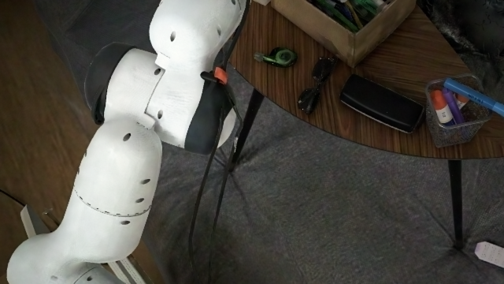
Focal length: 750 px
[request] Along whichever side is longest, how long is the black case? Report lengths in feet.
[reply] Roughly 0.5 ft
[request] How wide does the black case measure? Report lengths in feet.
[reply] Roughly 0.2 ft
